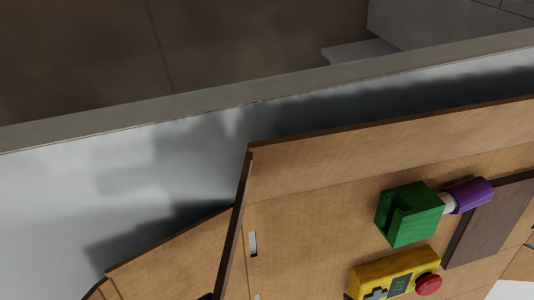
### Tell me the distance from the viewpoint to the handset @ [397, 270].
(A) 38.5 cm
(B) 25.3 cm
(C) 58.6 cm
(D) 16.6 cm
B

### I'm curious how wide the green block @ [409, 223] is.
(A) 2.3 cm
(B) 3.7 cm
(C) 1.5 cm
B

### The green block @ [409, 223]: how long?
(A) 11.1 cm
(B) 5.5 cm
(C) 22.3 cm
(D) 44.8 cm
B

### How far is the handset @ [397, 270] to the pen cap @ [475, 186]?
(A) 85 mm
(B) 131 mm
A

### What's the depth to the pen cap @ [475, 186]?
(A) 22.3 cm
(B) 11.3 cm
A

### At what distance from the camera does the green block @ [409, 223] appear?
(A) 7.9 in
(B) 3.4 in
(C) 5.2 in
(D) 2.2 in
A

